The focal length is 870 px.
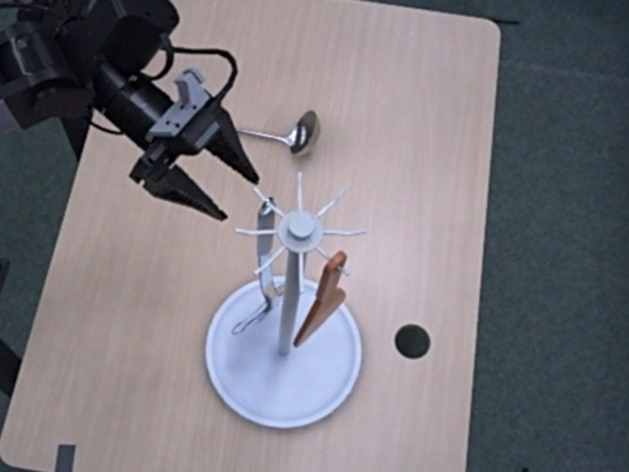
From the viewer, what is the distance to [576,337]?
1846 mm

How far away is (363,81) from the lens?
4.410ft

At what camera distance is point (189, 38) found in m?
1.358

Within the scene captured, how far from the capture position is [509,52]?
2.116 metres

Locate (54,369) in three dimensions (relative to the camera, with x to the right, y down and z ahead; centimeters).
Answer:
(-34.7, 17.8, 114.5)

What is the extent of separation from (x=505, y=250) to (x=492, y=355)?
0.239m

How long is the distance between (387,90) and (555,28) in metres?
0.984

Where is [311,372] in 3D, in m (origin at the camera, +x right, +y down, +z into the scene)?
(-0.004, 0.180, 1.153)

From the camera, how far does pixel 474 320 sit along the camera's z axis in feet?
3.952

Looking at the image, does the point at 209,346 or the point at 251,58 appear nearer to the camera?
the point at 209,346

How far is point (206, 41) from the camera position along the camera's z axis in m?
1.358

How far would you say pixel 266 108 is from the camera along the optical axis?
1316 mm

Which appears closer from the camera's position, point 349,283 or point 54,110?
point 54,110

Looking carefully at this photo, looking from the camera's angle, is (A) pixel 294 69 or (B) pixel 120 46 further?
(A) pixel 294 69

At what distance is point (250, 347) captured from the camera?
116.1 centimetres

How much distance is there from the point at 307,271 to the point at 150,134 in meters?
0.467

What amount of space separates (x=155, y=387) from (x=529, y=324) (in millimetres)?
971
